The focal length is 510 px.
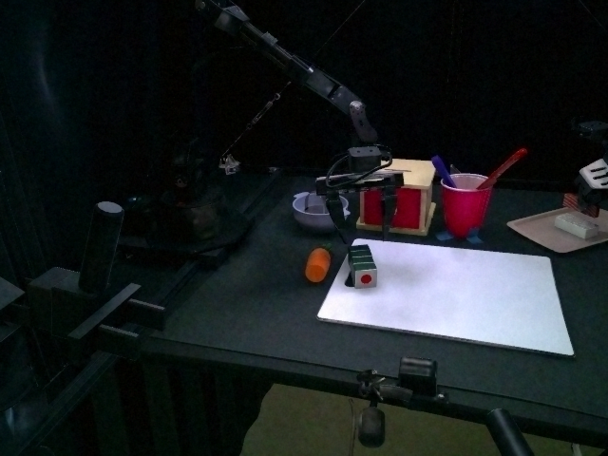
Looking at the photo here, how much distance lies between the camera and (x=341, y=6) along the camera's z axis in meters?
1.181

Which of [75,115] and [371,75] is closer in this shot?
[75,115]

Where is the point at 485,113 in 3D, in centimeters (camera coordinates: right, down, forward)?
(42.8, -26.9, 119.5)

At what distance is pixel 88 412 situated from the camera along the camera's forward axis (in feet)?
2.663

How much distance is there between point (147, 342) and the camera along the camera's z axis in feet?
2.510

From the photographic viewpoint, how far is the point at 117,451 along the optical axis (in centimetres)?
89.6

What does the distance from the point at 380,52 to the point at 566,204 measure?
1.761ft

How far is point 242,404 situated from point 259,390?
0.133 m

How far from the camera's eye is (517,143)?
3.952 feet

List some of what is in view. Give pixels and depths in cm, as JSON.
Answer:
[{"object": "white cutting board", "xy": [416, 276], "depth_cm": 88.3}, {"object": "toy sushi rice block", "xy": [575, 227], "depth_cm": 99.1}, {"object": "pink container", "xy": [463, 204], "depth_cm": 96.7}, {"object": "sushi slice", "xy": [360, 273], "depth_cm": 84.2}, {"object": "red utensil", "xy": [511, 161], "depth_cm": 87.6}]

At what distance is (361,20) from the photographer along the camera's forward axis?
3.880ft

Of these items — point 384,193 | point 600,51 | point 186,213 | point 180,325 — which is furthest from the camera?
point 600,51

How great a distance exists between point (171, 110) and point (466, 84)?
0.683 meters

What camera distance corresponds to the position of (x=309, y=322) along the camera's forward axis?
2.593ft

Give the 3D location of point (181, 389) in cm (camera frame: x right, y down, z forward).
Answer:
(-26.7, 35.4, 111.0)

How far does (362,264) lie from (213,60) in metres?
0.737

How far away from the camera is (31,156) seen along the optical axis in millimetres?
780

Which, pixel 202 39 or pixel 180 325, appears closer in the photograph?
pixel 180 325
